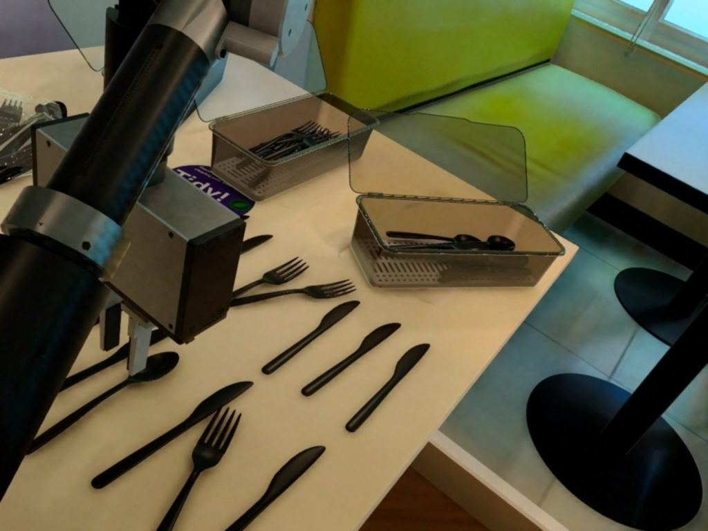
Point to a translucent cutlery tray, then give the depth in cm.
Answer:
(461, 172), 82.2 cm

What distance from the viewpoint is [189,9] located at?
0.293 m

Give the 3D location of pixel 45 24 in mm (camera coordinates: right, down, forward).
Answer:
(-596, -466, 1221)

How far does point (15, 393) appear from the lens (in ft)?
0.743

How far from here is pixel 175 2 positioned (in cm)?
29.3

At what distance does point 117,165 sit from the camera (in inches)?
10.37

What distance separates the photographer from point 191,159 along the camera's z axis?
2.757 ft

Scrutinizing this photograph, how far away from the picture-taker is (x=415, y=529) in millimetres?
1346

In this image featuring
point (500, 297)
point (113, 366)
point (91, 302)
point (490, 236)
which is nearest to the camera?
point (91, 302)

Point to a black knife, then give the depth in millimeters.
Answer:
(145, 452), 486 millimeters

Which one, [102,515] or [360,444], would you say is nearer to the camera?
[102,515]

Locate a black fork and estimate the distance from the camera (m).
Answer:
(314, 292), 0.692 m

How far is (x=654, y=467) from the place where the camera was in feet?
4.933

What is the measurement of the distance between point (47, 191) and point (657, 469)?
1595 millimetres

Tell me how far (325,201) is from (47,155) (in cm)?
46.9

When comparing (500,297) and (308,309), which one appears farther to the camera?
(500,297)

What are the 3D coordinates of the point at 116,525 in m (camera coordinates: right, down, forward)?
(-0.166, 0.182, 0.441)

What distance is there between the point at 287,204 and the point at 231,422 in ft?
1.169

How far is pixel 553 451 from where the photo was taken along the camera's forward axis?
1.452 meters

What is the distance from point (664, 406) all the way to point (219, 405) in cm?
118.7
